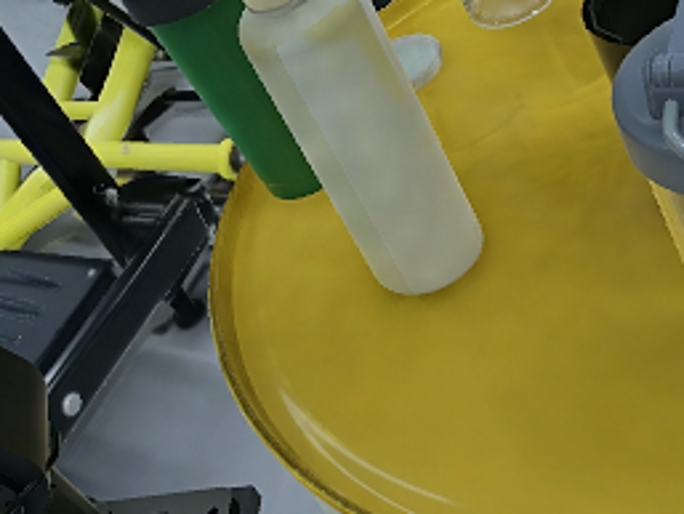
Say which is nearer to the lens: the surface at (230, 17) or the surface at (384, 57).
surface at (384, 57)
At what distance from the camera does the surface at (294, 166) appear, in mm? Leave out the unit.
700
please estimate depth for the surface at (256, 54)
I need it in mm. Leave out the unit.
498
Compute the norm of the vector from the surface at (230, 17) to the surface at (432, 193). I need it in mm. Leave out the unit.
174
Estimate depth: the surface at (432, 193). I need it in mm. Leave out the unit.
564
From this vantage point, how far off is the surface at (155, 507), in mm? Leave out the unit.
555
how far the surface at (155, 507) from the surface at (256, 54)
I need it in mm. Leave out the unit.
255
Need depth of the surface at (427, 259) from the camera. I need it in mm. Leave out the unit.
587
